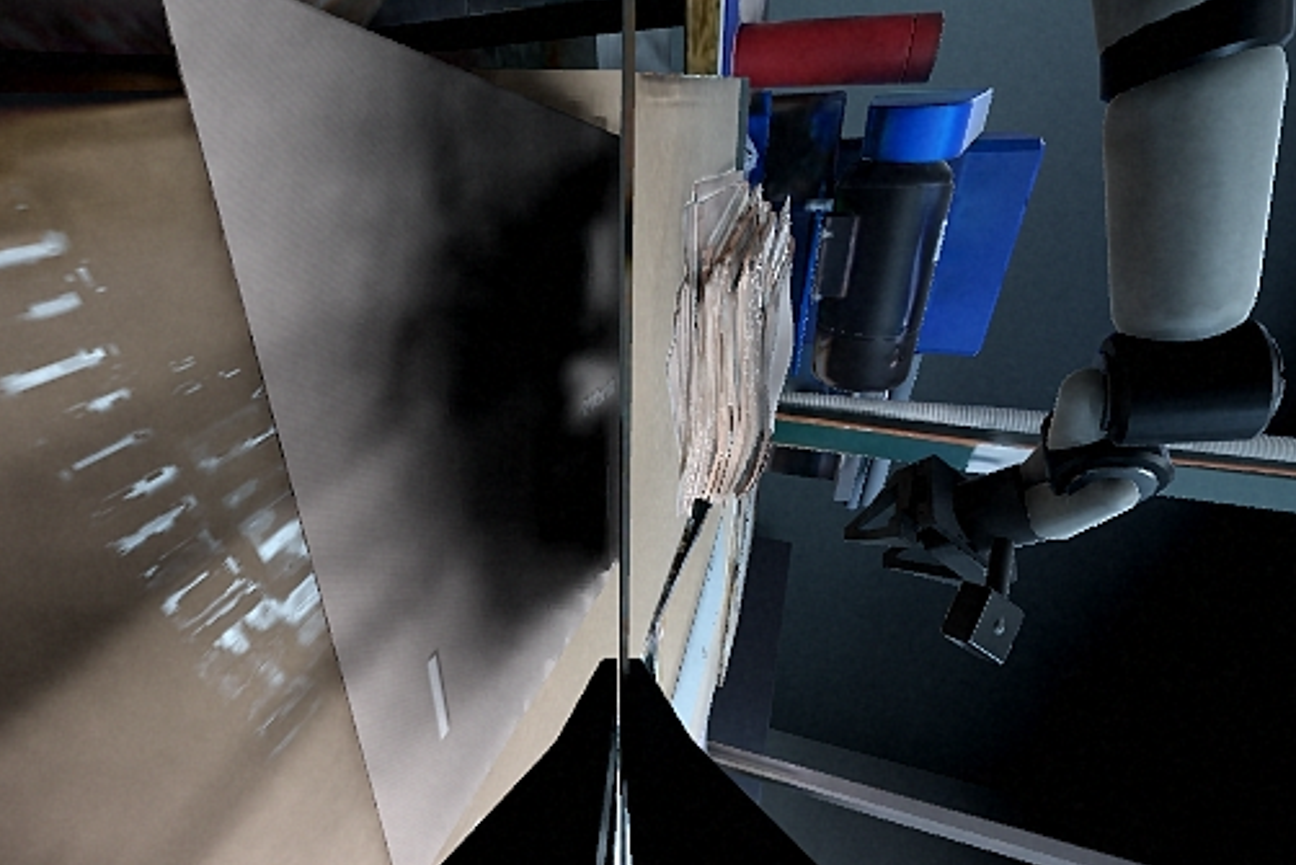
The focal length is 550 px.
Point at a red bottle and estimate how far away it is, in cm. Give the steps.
Position in the image: (879, 55)
Edges: (733, 52), (939, 47)
Apparent span = √((939 - 733)² + (52 - 47)²) = 206 px
True span ≈ 22.0 cm
Distance from the camera = focal length · true span / apparent span = 550 · 22.0 / 206 = 58.7 cm
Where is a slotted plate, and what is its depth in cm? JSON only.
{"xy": [626, 628], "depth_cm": 9.0}
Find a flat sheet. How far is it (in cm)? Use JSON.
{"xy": [427, 458], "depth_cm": 13.9}
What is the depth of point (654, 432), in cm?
35.8
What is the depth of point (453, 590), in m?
0.16
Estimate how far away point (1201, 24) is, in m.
0.23
